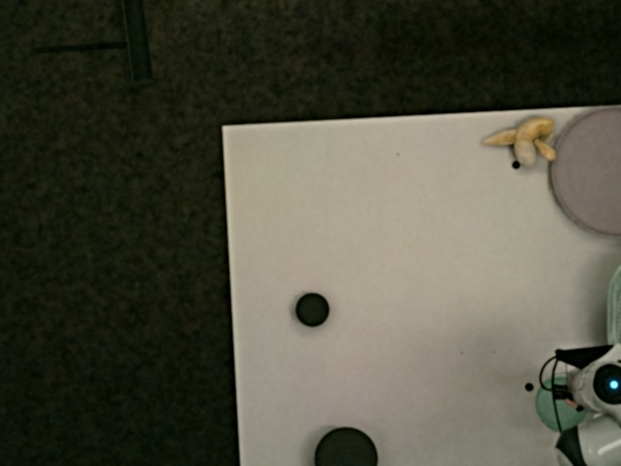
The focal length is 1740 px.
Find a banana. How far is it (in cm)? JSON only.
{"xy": [541, 129], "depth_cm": 346.1}
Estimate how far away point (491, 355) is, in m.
3.440
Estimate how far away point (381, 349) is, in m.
3.440
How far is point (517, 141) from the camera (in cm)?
345.8
